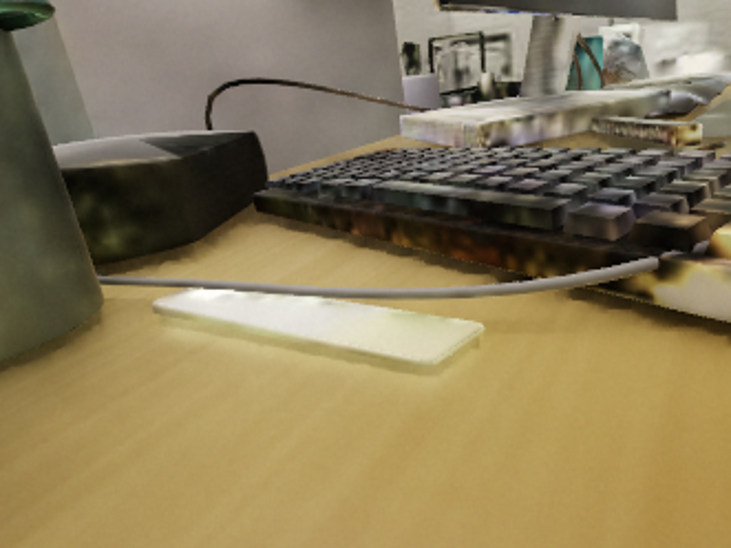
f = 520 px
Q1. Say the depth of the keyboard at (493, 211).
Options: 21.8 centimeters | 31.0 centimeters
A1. 21.8 centimeters

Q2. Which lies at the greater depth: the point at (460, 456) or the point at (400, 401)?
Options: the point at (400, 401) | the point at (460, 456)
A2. the point at (400, 401)

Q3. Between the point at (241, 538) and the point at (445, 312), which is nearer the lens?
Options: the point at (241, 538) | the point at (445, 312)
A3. the point at (241, 538)

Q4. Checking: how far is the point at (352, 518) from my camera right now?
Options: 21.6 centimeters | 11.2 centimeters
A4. 11.2 centimeters

